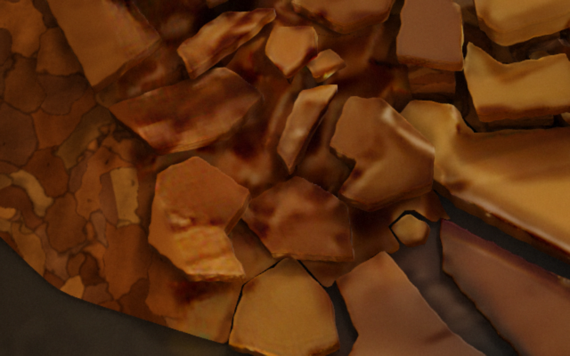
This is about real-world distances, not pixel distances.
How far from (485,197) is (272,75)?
10.7 centimetres

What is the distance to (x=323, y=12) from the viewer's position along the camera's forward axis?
2.375 feet

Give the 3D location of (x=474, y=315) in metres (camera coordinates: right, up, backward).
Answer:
(0.079, -0.057, -0.701)

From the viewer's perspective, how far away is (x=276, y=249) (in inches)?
27.89

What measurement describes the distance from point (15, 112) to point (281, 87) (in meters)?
0.12

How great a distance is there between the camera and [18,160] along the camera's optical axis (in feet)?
2.45

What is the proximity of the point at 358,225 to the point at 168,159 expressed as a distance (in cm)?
8.8

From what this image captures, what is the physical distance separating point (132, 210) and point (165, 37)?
0.08 metres

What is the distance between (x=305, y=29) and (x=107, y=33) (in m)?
0.09

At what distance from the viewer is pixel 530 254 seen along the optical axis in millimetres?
710

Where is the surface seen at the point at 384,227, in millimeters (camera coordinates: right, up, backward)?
(42, -21, -717)

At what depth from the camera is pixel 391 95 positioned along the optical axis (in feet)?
2.43

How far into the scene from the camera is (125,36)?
2.412 feet

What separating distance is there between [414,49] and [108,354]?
0.18 metres

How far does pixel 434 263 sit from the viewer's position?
2.341 feet

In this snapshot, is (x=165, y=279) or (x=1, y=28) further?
(x=1, y=28)

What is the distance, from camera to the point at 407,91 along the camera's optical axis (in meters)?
0.74

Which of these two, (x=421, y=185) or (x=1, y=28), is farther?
(x=1, y=28)

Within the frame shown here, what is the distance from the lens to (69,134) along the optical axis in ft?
2.44

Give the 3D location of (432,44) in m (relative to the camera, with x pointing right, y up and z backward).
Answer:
(0.062, 0.056, -0.705)
